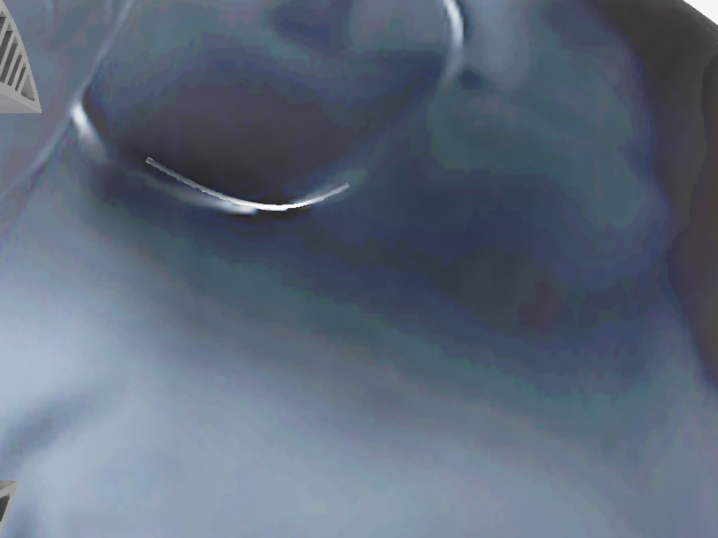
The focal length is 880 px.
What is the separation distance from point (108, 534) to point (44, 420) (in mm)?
31

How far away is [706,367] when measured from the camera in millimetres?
209

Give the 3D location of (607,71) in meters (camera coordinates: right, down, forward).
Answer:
(0.062, -0.050, 0.222)

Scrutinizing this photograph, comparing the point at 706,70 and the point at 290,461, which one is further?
the point at 706,70

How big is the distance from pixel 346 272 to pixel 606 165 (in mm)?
66

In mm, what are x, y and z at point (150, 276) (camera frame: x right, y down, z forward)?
(-48, 2, 204)

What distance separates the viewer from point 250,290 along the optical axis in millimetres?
200

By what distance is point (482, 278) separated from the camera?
0.622ft

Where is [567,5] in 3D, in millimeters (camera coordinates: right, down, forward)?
(55, -69, 232)

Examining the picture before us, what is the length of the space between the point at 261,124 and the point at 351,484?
0.287 feet

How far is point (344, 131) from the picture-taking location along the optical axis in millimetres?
213

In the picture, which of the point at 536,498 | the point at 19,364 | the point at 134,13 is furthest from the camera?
the point at 134,13

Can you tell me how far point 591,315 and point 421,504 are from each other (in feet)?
0.179

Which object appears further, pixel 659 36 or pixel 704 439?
pixel 659 36

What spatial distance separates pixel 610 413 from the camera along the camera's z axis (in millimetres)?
190

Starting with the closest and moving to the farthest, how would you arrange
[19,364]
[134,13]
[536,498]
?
1. [536,498]
2. [19,364]
3. [134,13]

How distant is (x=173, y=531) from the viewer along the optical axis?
0.202 meters

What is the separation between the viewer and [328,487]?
0.193 m

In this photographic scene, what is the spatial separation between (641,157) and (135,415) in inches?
5.28

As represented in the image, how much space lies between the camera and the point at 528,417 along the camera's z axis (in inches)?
7.32

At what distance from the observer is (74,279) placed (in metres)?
0.210
